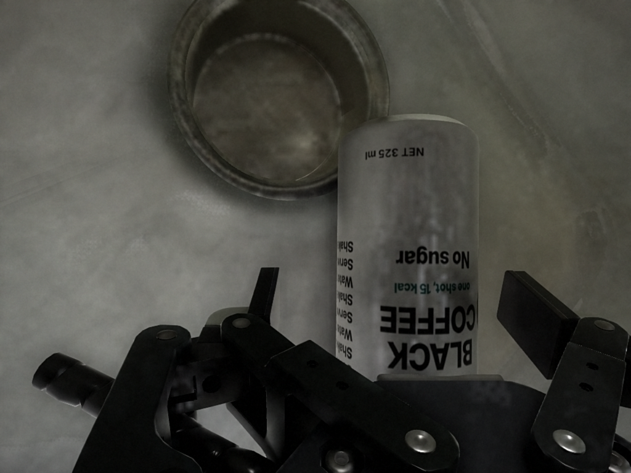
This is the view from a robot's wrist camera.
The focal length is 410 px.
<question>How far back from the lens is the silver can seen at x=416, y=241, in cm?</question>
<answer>14.3 centimeters</answer>
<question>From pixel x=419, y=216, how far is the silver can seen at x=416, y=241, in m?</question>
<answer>0.009 meters</answer>
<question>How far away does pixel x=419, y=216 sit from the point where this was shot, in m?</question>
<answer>0.143 meters</answer>
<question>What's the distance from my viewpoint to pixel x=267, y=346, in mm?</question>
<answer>99 millimeters</answer>
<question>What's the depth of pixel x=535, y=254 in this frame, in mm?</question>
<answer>230 millimeters</answer>
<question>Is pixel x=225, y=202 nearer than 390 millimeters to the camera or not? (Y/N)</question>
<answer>Y</answer>
